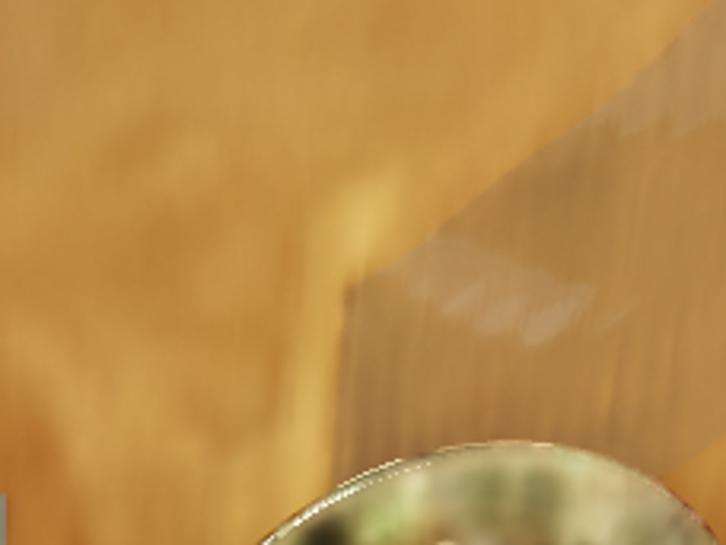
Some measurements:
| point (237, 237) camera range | 203 millimeters |
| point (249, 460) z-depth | 213 millimeters |
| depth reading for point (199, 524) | 214 millimeters |
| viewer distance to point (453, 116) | 204 millimeters |
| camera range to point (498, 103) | 205 millimeters |
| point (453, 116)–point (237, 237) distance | 23 millimeters |
